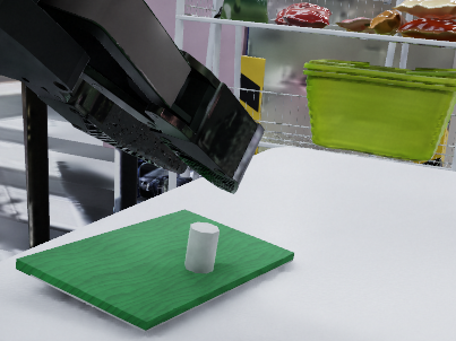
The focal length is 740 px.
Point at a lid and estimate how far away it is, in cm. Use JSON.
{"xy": [162, 252], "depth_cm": 44.6}
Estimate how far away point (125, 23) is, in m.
0.24
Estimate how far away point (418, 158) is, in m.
1.72
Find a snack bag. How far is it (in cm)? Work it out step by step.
Location: (318, 15)
Edge pixels: (285, 13), (328, 17)
Apparent span = √((328 - 285)² + (17 - 13)²) = 43 px
Real span ≈ 10.1 cm
Distance from the camera = focal length × real span / apparent span = 740 × 10.1 / 43 = 173.8 cm
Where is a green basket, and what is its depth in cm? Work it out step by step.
Location: (371, 119)
Edge pixels: (307, 105), (450, 116)
Apparent span = √((450 - 307)² + (116 - 105)²) = 143 px
Real span ≈ 33.3 cm
Distance from the camera = focal length × real span / apparent span = 740 × 33.3 / 143 = 172.3 cm
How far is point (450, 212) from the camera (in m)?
0.66
